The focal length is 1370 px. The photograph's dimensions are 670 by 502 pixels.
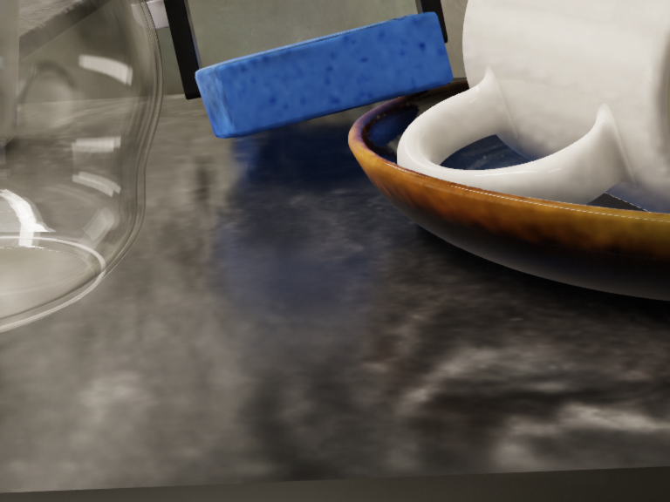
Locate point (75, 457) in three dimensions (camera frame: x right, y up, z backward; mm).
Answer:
(-49, -39, -258)

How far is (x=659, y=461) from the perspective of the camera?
0.787 feet

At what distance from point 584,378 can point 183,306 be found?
105 mm

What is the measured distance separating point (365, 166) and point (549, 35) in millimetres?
55

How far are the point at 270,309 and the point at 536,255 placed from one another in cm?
6.7

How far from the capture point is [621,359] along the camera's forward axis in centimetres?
28.4

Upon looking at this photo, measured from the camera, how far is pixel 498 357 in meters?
0.29

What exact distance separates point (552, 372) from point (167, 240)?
0.14 m

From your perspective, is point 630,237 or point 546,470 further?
point 630,237

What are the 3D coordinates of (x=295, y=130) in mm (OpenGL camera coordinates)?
(-15, 45, -508)

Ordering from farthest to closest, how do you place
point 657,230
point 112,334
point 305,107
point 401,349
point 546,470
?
point 305,107, point 112,334, point 401,349, point 657,230, point 546,470

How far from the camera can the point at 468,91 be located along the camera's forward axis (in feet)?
1.21

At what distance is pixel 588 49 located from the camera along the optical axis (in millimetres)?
317

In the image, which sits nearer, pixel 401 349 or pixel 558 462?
pixel 558 462

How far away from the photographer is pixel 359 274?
13.66 inches

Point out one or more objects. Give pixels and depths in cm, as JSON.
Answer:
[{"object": "blue sponge", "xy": [333, 58], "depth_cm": 41.7}]

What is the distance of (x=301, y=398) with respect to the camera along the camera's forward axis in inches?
10.87

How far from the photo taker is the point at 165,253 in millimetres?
375
